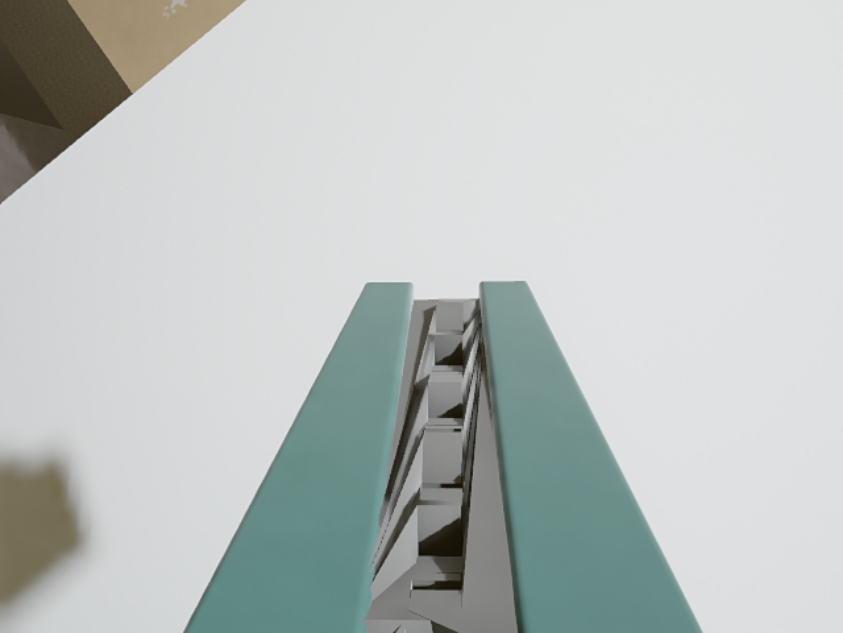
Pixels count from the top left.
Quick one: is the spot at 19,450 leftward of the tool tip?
yes
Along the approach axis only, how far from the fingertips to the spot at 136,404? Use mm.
113 millimetres
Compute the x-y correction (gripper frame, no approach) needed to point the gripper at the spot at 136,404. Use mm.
72 millimetres to the left / 52 millimetres down
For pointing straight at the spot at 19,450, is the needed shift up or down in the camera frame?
down
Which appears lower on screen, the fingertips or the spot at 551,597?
the spot at 551,597
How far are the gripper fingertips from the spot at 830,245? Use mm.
124 millimetres
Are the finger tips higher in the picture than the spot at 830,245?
no
